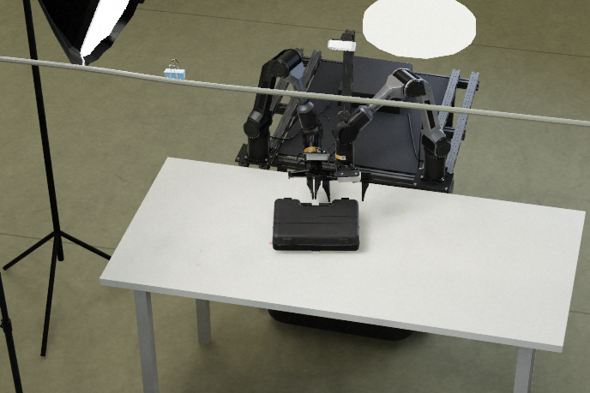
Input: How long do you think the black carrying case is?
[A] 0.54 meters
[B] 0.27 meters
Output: B
